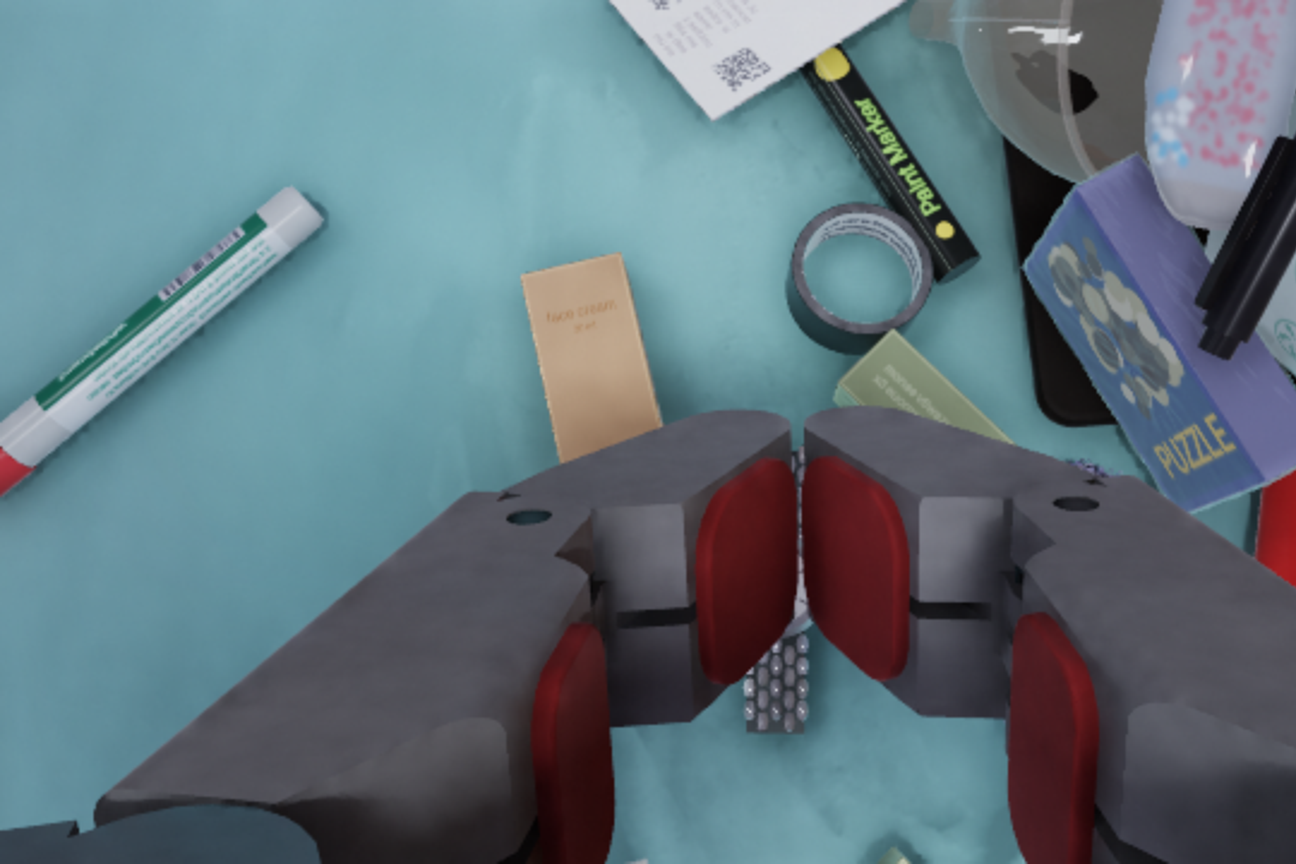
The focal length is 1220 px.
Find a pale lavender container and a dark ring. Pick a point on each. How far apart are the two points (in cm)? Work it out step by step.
Pale lavender container: pixel (1251, 70), depth ≈ 25.6 cm
Dark ring: pixel (850, 219), depth ≈ 34.0 cm
Offset across the image ≈ 8.0 cm
Depth offset = 34.0 − 25.6 = 8.4 cm
Total distance = √(offset across the image² + depth offset²) = √(8.0² + 8.4²) = 11.6 cm
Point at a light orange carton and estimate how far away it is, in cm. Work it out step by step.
Location: (579, 320)
Opposite edges: (540, 368), (645, 344)
Apparent size = √((645 − 540)² + (368 − 344)²) = 108 px
Physical size ≈ 2.8 cm
Distance = focal length × physical size ÷ apparent size = 1220 × 2.8 ÷ 108 = 31.6 cm
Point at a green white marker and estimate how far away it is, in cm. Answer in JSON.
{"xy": [104, 370], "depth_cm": 32.5}
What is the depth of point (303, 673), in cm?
12.2
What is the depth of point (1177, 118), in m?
0.262
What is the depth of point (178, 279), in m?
0.330
